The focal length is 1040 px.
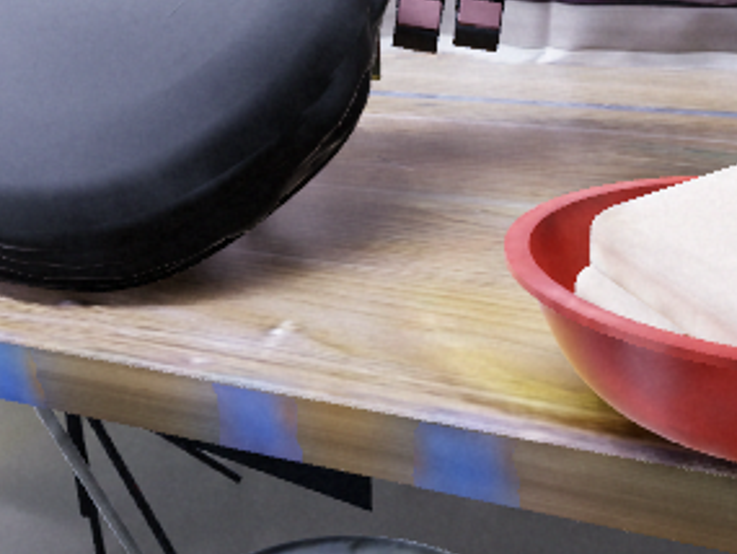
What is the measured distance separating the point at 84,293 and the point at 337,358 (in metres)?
0.117

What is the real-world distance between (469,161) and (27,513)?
150.5cm

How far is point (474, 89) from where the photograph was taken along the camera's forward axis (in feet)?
2.620

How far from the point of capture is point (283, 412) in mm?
317

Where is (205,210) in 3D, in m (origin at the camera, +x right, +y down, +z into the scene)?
(-0.059, -0.024, 0.384)

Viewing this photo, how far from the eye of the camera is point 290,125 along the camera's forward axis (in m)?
0.403

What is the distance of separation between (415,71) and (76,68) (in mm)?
482

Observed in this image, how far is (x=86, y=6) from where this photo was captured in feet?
1.564

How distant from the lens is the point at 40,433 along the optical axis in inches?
83.76

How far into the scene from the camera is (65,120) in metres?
0.410

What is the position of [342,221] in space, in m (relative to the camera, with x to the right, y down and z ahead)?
(-0.012, -0.025, 0.479)

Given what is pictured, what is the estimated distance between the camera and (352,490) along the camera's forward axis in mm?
1332

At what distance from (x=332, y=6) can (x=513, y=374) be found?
7.57 inches

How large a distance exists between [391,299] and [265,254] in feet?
0.245

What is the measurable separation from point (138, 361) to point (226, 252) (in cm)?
11.0

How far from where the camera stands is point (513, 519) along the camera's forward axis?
1.779 meters

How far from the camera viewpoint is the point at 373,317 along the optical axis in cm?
36.8

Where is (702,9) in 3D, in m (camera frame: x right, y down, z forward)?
(0.270, -0.216, 0.841)
